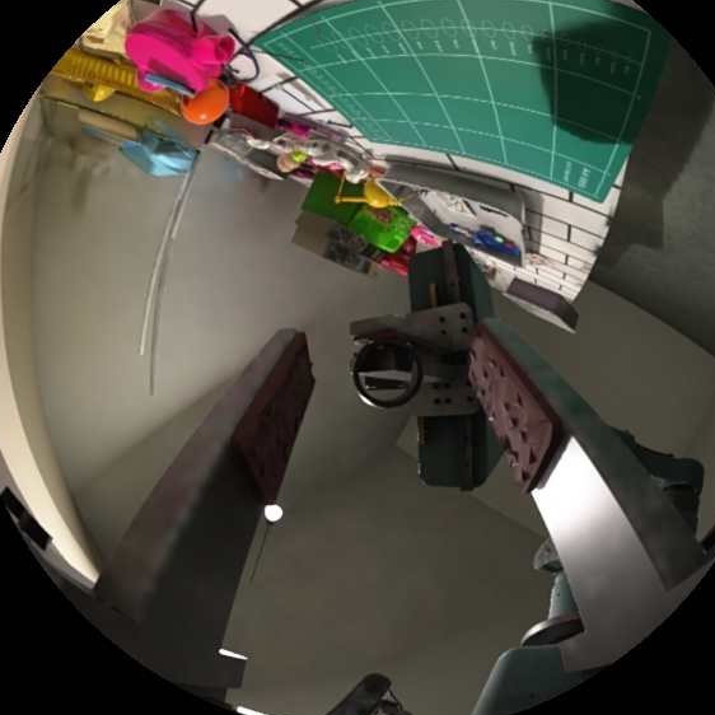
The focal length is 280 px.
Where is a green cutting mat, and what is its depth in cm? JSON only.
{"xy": [512, 110], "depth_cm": 15.9}
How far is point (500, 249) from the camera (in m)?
0.562
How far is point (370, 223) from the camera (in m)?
0.596
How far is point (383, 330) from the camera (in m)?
0.094
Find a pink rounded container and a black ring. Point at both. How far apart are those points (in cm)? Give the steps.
Pink rounded container: pixel (201, 59), depth ≈ 13.7 cm
Black ring: pixel (411, 392), depth ≈ 8.7 cm
Gap in the image plane ≈ 30.4 cm
Depth gap = 13.7 - 8.7 = 5.0 cm
Distance = √(gap in the image plane² + depth gap²) = √(30.4² + 5.0²) = 30.8 cm
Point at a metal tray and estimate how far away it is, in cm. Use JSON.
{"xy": [498, 224], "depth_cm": 47.0}
